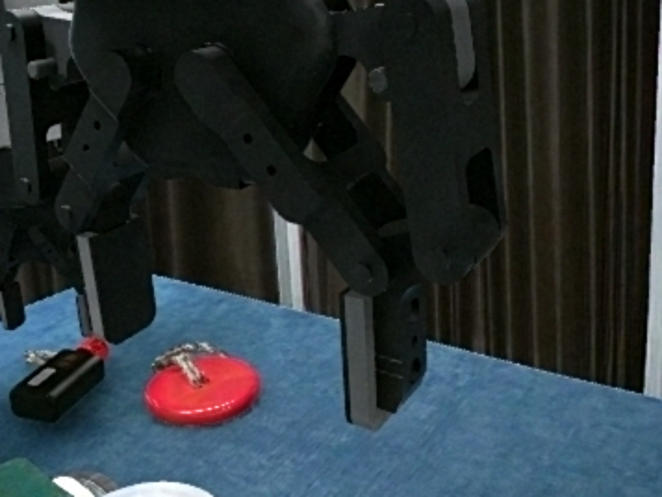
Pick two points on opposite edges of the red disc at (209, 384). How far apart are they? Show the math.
Real size ~ 9.5 cm
Edge pixels: (148, 384), (259, 384)
Size in the image = 259 - 148 = 111 px
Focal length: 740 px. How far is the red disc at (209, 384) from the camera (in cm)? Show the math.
Distance from the camera = focal length * real size / size in the image = 740 * 9.5 / 111 = 63.3 cm
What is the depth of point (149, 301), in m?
0.24
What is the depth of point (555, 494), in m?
0.47
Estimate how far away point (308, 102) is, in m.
0.17
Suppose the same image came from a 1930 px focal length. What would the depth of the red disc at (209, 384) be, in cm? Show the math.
Distance from the camera = focal length * real size / size in the image = 1930 * 9.5 / 111 = 165.2 cm
